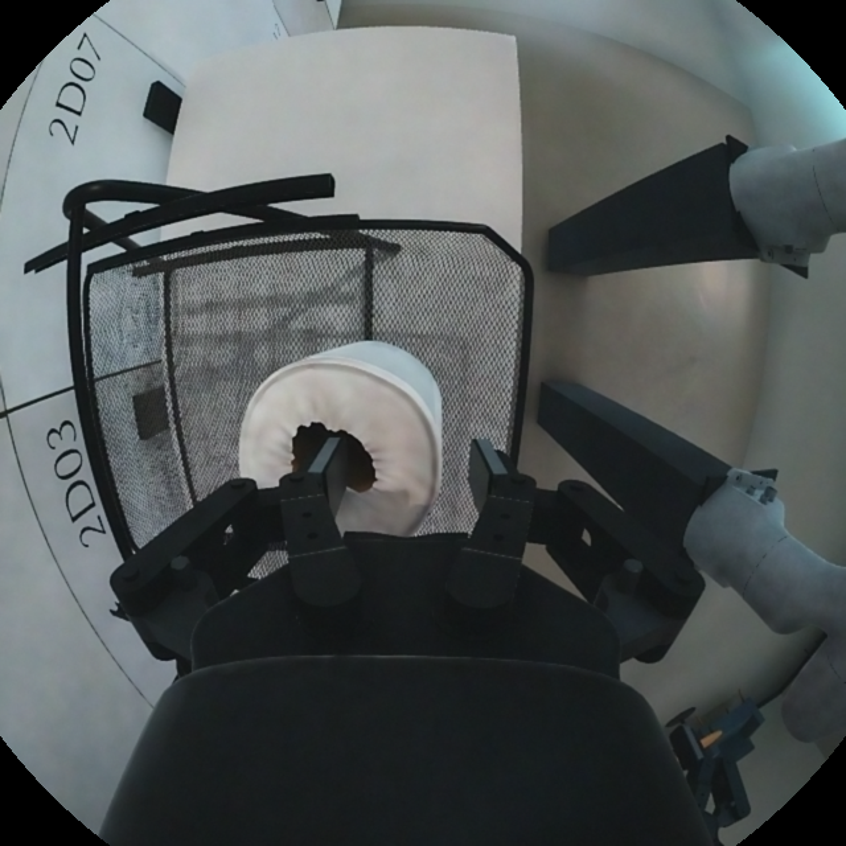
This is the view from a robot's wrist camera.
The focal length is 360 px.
Input: What's the forward offset of the black mesh file tray located at 436,225 from the fingertips along the tool axis in mm? Return JSON.
Output: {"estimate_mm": 73}
Input: What's the forward offset of the spot at pixel 52,378 from the fingertips along the tool axis in mm? Return JSON.
Output: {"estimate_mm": 62}
Input: What's the forward offset of the spot at pixel 463,213 from the fingertips along the tool axis in mm? Return JSON.
Output: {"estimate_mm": 219}
Input: What's the forward offset of the spot at pixel 61,319 from the fingertips along the tool axis in mm? Return JSON.
Output: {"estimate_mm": 81}
Input: the move, not forward, that aims the claw at the black mesh file tray located at 436,225 in mm? Return JSON. Count right and up as positive.
Output: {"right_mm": 16, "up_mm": 113}
Input: Which way to the spot at pixel 463,213 from the tool tip, left or right? Return JSON.
Output: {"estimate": "right"}
Input: how far should the hand go to the side and up or down to be in front of the spot at pixel 52,378
[mm] Return JSON. Count right and up as positive.
Output: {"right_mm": -308, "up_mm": 40}
Input: distance left right from fingers to the spot at pixel 61,319 in mm? Return JSON. Positive means right.
Output: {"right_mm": -307}
